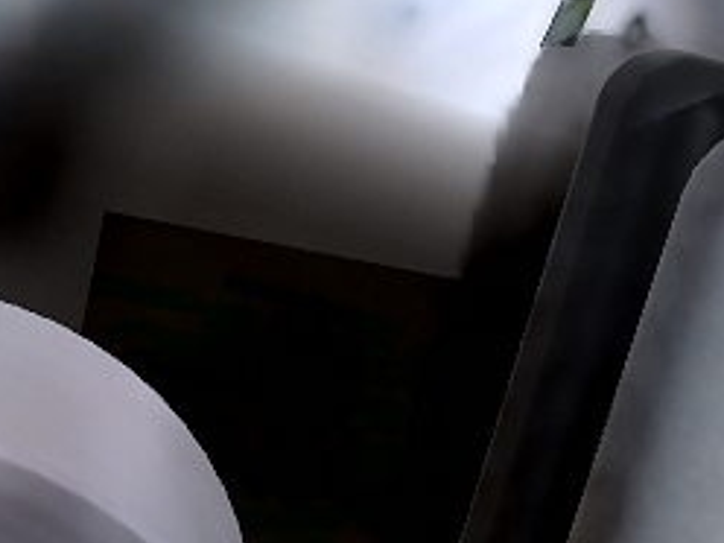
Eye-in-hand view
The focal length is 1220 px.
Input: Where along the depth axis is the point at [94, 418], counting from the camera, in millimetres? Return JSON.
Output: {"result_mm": 148}
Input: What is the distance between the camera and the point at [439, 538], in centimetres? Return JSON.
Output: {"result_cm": 57.7}
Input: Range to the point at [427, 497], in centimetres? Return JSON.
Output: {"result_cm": 57.1}
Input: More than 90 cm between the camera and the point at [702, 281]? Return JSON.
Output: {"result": false}
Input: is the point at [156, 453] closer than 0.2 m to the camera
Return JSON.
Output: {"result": true}
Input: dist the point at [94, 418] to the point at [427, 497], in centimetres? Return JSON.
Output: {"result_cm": 43.5}
